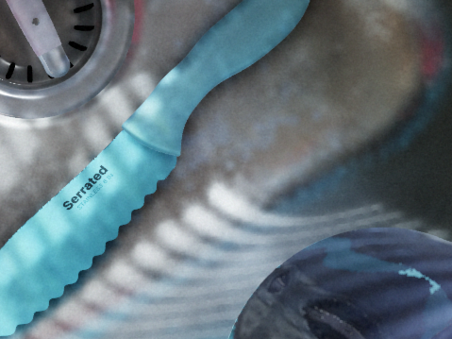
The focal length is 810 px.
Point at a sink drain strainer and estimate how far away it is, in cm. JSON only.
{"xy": [89, 80], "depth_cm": 43.2}
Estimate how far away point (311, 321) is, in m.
0.166
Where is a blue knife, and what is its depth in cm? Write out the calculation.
Pixel: (231, 50)
Opposite edges: (104, 148), (152, 193)
Apparent size = sqrt((152 - 104)^2 + (193 - 148)^2) = 66 px
True size ≈ 3.4 cm
Distance = focal length * true size / apparent size = 810 * 3.4 / 66 = 41.7 cm
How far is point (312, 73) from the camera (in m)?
0.440
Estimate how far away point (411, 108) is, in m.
0.426
